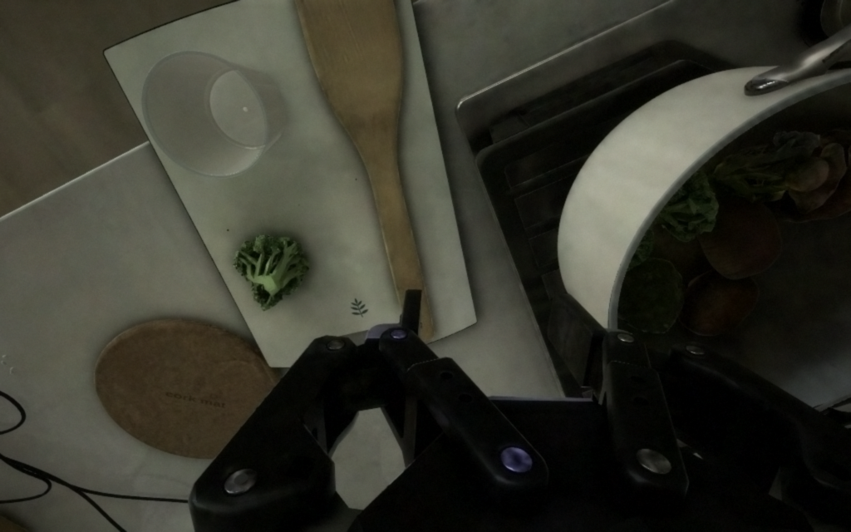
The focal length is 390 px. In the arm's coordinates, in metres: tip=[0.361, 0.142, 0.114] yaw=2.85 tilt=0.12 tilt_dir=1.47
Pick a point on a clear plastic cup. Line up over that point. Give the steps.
Clear plastic cup: pixel (238, 103)
Going straight down, the gripper lands at: (447, 196)
Gap right in the picture ≈ -0.155 m
Gap up in the picture ≈ 0.065 m
Picture right, in the arm's axes = (cos(yaw), sin(yaw)) = (cos(2.85), sin(2.85)) = (-0.958, 0.287)
Picture up, in the arm's axes = (-sin(yaw), cos(yaw)) = (-0.287, -0.958)
Move = gap right × picture right + gap up × picture up = -0.155 × (-0.958, 0.287) + 0.065 × (-0.287, -0.958) = (0.130, -0.107) m
Target = tip + move = (0.361, 0.142) + (0.130, -0.107) = (0.491, 0.035) m
Distance to move = √(0.130² + (-0.107)²) = 0.168 m
Already lined up (within 0.02 m)? 0.168 ≥ 0.02, so no
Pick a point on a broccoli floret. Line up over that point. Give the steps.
Broccoli floret: pixel (282, 278)
Going straight down, the gripper lands at: (447, 196)
Gap right in the picture ≈ -0.132 m
Gap up in the picture ≈ -0.064 m
Picture right, in the arm's axes = (cos(yaw), sin(yaw)) = (cos(2.85), sin(2.85)) = (-0.958, 0.287)
Picture up, in the arm's axes = (-sin(yaw), cos(yaw)) = (-0.287, -0.958)
Move = gap right × picture right + gap up × picture up = -0.132 × (-0.958, 0.287) + (-0.064) × (-0.287, -0.958) = (0.145, 0.023) m
Target = tip + move = (0.361, 0.142) + (0.145, 0.023) = (0.506, 0.165) m
Distance to move = √(0.145² + 0.023²) = 0.147 m
Already lined up (within 0.02 m)? 0.147 ≥ 0.02, so no
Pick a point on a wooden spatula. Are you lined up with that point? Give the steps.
Wooden spatula: pixel (356, 61)
Going straight down, the gripper lands at: (447, 196)
Gap right in the picture ≈ -0.070 m
Gap up in the picture ≈ 0.096 m
Picture right, in the arm's axes = (cos(yaw), sin(yaw)) = (cos(2.85), sin(2.85)) = (-0.958, 0.287)
Picture up, in the arm's axes = (-sin(yaw), cos(yaw)) = (-0.287, -0.958)
Move = gap right × picture right + gap up × picture up = -0.070 × (-0.958, 0.287) + 0.096 × (-0.287, -0.958) = (0.040, -0.112) m
Target = tip + move = (0.361, 0.142) + (0.040, -0.112) = (0.401, 0.030) m
Distance to move = √(0.040² + (-0.112)²) = 0.119 m
Lined up (within 0.02 m)? 0.119 ≥ 0.02, so no
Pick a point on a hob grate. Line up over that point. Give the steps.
Hob grate: pixel (558, 128)
Going straight down, the gripper lands at: (447, 196)
Gap right in the picture ≈ 0.069 m
Gap up in the picture ≈ 0.062 m
Picture right, in the arm's axes = (cos(yaw), sin(yaw)) = (cos(2.85), sin(2.85)) = (-0.958, 0.287)
Picture up, in the arm's axes = (-sin(yaw), cos(yaw)) = (-0.287, -0.958)
Move = gap right × picture right + gap up × picture up = 0.069 × (-0.958, 0.287) + 0.062 × (-0.287, -0.958) = (-0.084, -0.040) m
Target = tip + move = (0.361, 0.142) + (-0.084, -0.040) = (0.277, 0.102) m
Distance to move = √((-0.084)² + (-0.040)²) = 0.093 m
Already lined up (within 0.02 m)? 0.093 ≥ 0.02, so no
